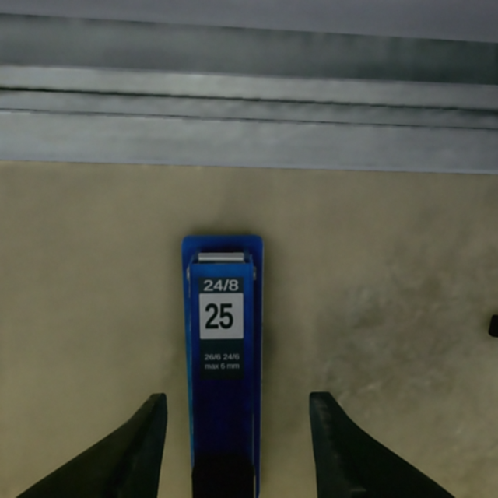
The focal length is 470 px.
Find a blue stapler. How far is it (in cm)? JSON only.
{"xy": [234, 329], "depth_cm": 17.5}
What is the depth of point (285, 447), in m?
0.24
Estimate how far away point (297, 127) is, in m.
0.21
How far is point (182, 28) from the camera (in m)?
0.23
